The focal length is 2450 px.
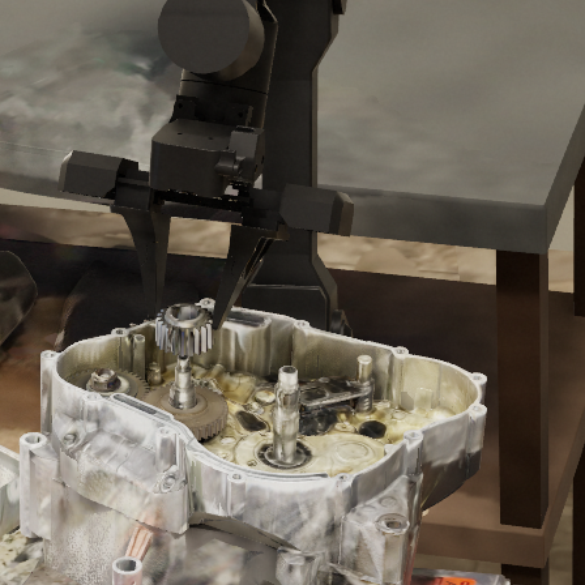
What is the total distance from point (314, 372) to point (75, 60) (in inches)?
41.36

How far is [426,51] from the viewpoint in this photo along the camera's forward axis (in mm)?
2659

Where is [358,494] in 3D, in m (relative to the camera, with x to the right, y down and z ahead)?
(0.042, 0.128, 1.554)

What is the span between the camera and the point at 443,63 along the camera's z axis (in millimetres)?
2633

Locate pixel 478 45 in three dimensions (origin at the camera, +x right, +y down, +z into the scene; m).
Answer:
(0.203, -0.269, 2.666)

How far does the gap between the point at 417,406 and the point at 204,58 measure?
328 millimetres

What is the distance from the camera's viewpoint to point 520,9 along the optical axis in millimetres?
2736

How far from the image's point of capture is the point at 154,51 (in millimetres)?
2696

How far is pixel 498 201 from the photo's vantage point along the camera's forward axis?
237.6cm

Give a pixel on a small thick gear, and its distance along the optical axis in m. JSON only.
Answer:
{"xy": [187, 334], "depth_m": 1.589}

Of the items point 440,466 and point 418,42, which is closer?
point 440,466

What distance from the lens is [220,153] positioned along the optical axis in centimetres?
151.3

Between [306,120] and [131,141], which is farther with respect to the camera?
[131,141]

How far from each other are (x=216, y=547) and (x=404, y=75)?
1100 millimetres

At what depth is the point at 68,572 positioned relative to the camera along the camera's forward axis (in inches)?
65.66

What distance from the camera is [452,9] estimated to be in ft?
9.007

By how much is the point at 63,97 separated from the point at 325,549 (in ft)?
3.756

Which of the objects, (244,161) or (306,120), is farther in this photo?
(306,120)
